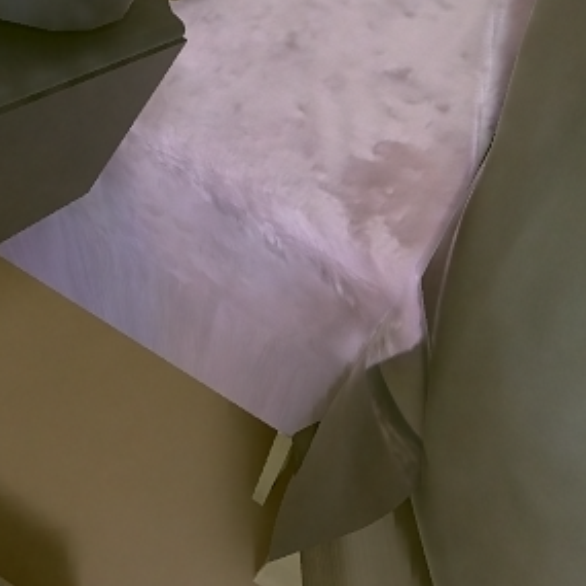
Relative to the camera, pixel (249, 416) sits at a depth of 108.4 cm.
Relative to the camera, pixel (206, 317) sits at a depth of 51.2 cm.
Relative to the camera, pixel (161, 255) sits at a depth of 47.5 cm.
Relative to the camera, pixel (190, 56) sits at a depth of 38.4 cm.
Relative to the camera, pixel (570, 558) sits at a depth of 31.2 cm.
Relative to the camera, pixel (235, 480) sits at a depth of 105.3 cm.
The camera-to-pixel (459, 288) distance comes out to 36.1 cm.
